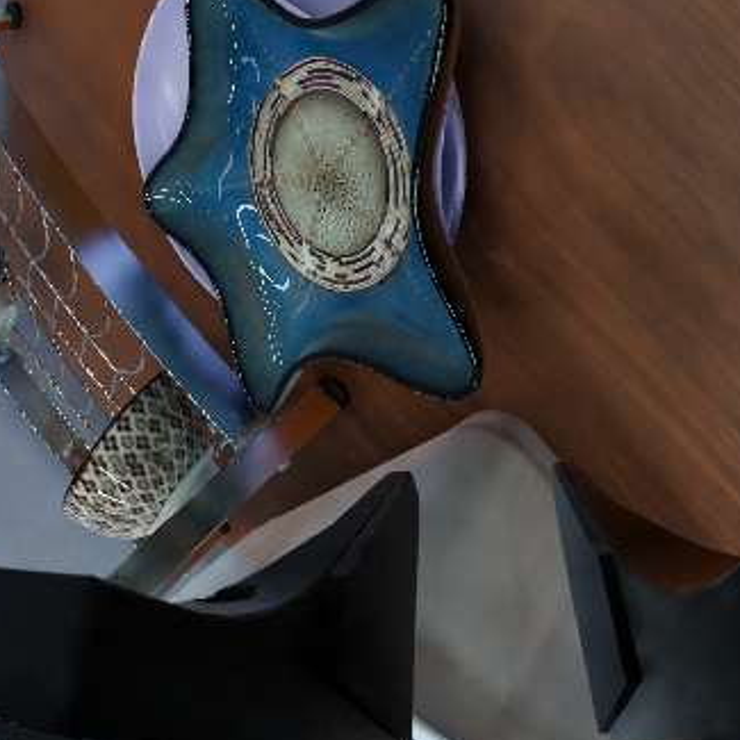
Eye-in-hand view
camera to the metal dish rack seen at column 155, row 326 longer than camera to the blue star-shaped plate seen at column 335, row 169?
A) No
B) Yes
B
What's the camera's distance to pixel column 563, row 142?
A) 0.149 meters
B) 0.218 meters
B
If I'm looking through this camera, how far away is pixel column 420, row 48?
A) 0.095 meters
B) 0.191 meters
B
which is deeper pixel column 69, row 713 or pixel column 319, row 240
A) pixel column 319, row 240
B) pixel column 69, row 713
A
Using depth, how far is the blue star-shaped plate seen at column 335, row 169 from pixel column 543, row 210?
A) 0.091 meters
B) 0.041 meters
C) 0.061 meters
A
